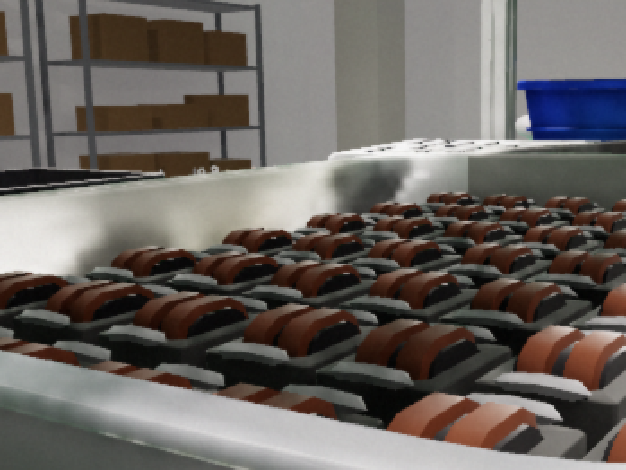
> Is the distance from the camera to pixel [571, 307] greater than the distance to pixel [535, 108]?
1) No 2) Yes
1
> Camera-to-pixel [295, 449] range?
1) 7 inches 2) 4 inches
2
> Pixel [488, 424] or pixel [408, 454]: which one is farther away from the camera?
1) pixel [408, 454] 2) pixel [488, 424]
2
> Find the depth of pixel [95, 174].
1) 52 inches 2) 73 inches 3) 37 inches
1
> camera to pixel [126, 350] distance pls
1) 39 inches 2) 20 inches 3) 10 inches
3
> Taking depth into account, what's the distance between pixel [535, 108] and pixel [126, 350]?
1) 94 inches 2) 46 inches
2
